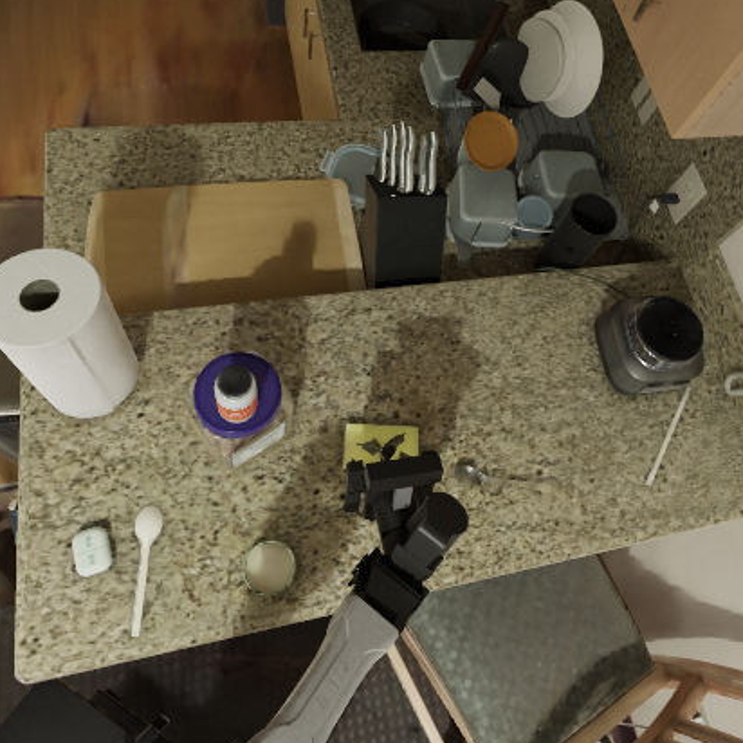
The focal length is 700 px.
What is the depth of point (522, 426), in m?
1.19
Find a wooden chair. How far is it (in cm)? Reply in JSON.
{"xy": [516, 695], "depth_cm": 131.1}
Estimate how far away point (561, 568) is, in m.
1.43
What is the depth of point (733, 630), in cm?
140.1
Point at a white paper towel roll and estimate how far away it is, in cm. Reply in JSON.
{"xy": [85, 332], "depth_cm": 84.7}
